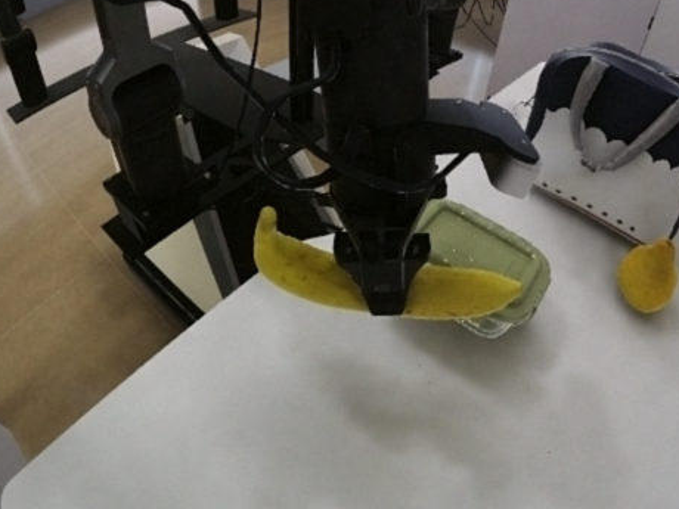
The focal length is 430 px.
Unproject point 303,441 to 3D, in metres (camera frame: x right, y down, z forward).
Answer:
(-0.028, 0.144, 0.313)

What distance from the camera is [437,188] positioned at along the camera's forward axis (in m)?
0.247

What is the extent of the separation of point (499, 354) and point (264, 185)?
0.708m

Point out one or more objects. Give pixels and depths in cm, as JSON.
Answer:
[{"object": "yellow banana", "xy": [285, 263], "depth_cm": 27.1}, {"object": "lunch bag", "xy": [644, 163], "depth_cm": 39.4}, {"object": "yellow pear", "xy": [636, 279], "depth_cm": 38.1}]

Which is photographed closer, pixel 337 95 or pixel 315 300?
pixel 337 95

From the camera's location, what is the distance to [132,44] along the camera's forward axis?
13.90 inches

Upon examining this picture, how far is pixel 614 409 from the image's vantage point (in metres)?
0.330

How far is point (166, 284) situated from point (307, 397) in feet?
3.126

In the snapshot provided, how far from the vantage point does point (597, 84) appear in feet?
1.265

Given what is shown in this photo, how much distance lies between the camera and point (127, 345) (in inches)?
46.68

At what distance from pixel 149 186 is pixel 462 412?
15.92 inches

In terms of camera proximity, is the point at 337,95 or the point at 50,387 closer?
the point at 337,95

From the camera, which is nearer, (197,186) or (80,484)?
(80,484)

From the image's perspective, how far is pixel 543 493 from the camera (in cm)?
28.3

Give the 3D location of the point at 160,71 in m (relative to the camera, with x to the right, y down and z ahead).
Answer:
(-0.187, -0.193, 0.402)

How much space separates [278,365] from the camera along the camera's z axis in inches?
14.05

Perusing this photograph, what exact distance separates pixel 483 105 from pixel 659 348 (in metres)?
0.346

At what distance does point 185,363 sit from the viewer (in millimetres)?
354
